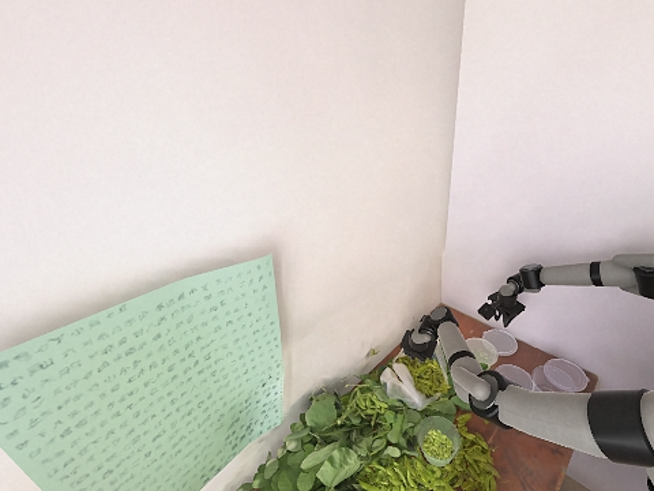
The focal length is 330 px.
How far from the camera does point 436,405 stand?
3.061 ft

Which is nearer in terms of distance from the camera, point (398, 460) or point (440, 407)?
point (398, 460)

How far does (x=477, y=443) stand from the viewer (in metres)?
0.855

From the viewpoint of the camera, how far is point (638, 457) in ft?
1.142

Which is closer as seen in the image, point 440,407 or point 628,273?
point 628,273

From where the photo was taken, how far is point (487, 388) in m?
0.562

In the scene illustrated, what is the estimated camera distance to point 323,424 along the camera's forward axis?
0.863 metres

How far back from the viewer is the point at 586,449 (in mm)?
403

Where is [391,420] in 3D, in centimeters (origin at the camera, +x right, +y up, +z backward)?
(18.6, -48.3, -88.4)

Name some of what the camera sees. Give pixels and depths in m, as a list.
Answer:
- clear plastic bowl (442, 423): 0.876 m
- translucent plastic bag (409, 398): 0.885 m

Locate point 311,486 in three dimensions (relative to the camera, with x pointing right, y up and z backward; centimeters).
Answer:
(-2.8, -55.4, -76.0)

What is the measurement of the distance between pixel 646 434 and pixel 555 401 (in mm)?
117

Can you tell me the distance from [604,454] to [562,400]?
0.074 m

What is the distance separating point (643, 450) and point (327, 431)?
26.62 inches

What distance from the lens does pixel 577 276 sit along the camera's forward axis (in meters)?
0.773

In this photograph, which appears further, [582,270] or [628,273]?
[582,270]

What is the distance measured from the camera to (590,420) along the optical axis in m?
0.391

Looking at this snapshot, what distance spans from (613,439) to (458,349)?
35.0 centimetres
